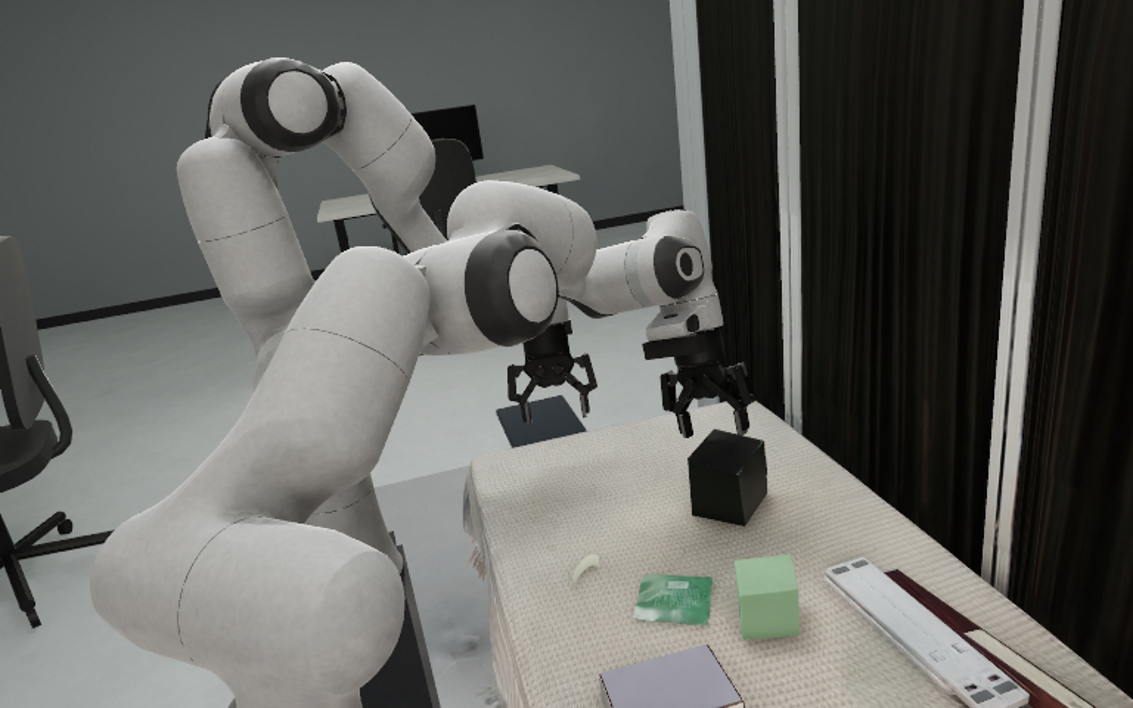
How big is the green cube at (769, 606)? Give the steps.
Physical span ~ 9.3 cm
Endpoints: (764, 557), (772, 636)
Span in pixels = sqrt((772 - 764)**2 + (636 - 557)**2) = 79 px
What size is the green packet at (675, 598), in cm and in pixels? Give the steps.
Physical span ~ 9.4 cm
Endpoints: (638, 596), (711, 601)
Span in pixels = sqrt((711 - 638)**2 + (601 - 596)**2) = 73 px
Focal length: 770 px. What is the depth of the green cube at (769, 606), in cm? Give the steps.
Distance = focal length * physical span / span in pixels = 770 * 9.3 / 79 = 90.6 cm
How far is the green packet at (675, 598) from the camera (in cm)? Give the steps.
Distance = focal length * physical span / span in pixels = 770 * 9.4 / 73 = 99.2 cm
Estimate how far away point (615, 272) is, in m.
1.05
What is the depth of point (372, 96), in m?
0.98
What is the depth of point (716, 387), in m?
1.12
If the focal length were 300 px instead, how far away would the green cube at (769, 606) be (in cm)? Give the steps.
Distance = focal length * physical span / span in pixels = 300 * 9.3 / 79 = 35.3 cm
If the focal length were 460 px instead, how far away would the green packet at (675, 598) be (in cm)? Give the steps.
Distance = focal length * physical span / span in pixels = 460 * 9.4 / 73 = 59.2 cm
